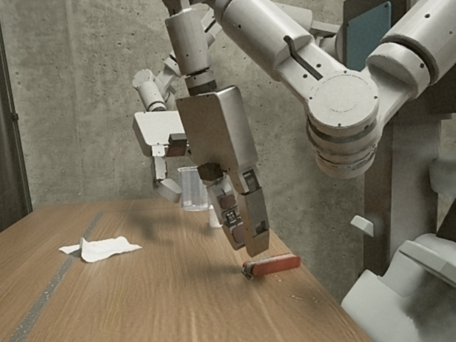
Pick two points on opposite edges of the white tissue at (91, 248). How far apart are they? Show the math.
True span ≈ 17.7 cm
Edge pixels: (59, 248), (133, 249)
Apparent span = √((133 − 59)² + (249 − 248)²) = 74 px
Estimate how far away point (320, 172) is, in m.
1.790
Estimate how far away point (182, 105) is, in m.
0.820
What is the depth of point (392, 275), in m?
1.074
